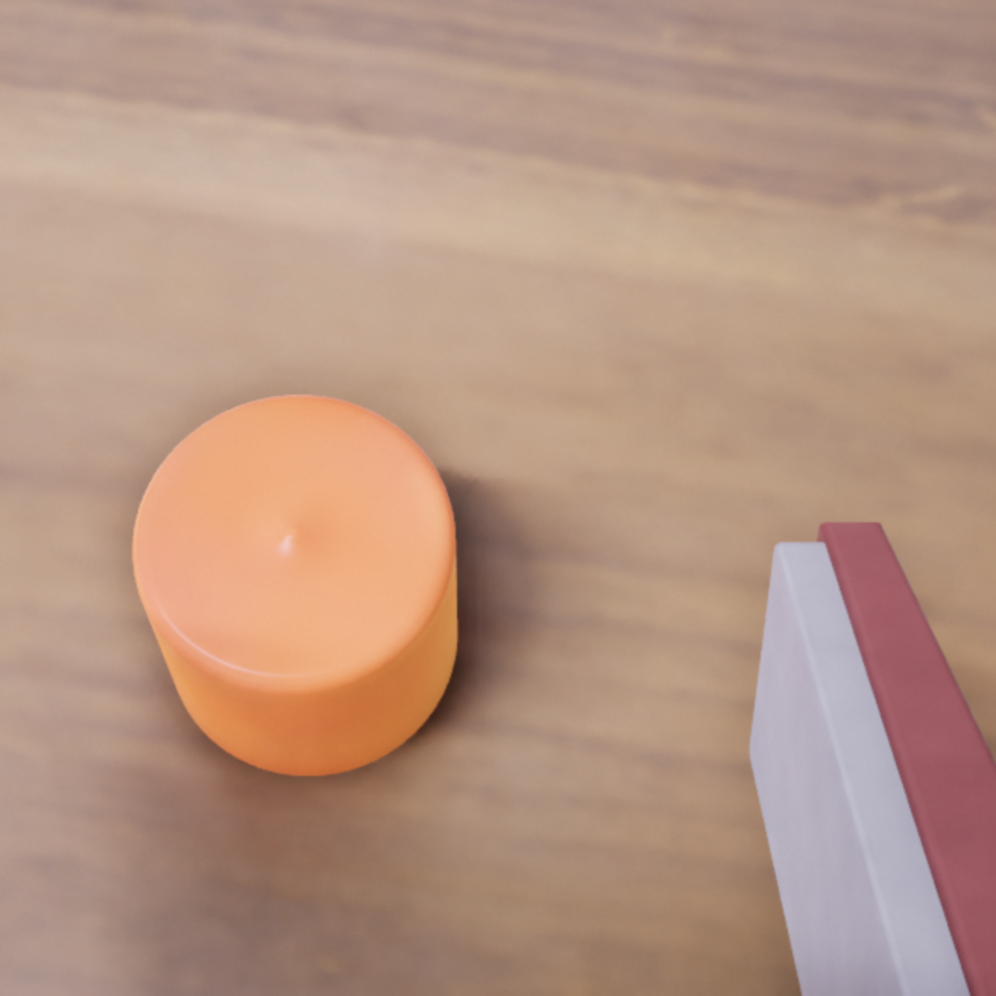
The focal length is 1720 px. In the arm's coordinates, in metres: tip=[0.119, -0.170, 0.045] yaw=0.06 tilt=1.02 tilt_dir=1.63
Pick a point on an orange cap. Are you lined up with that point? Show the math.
Orange cap: at (298, 588)
Going straight down, the gripper lands at: (357, 819)
Gap right in the picture ≈ -0.004 m
Gap up in the picture ≈ 0.013 m
Picture right, in the arm's axes = (cos(yaw), sin(yaw)) = (cos(0.06), sin(0.06)) = (0.998, 0.060)
Picture up, in the arm's axes = (-sin(yaw), cos(yaw)) = (-0.060, 0.998)
Move = gap right × picture right + gap up × picture up = -0.004 × (0.998, 0.060) + 0.013 × (-0.060, 0.998) = (-0.005, 0.013) m
New position = tip + move = (0.119, -0.170) + (-0.005, 0.013) = (0.114, -0.157) m
Length of the move = √((-0.005)² + 0.013²) = 0.014 m
Lined up (within 0.02 m)? 0.014 < 0.02, so yes
